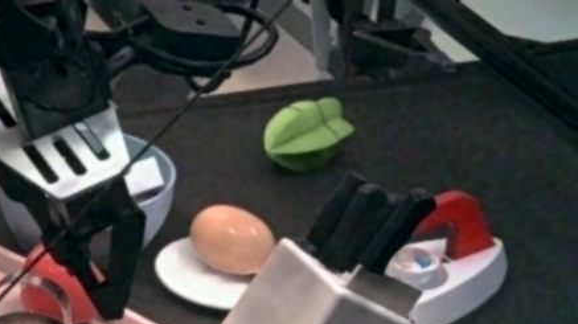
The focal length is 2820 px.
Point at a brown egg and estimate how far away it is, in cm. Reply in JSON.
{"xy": [213, 241], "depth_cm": 185.3}
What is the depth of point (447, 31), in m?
2.258
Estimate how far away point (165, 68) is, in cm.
147.8
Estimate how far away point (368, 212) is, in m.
1.618
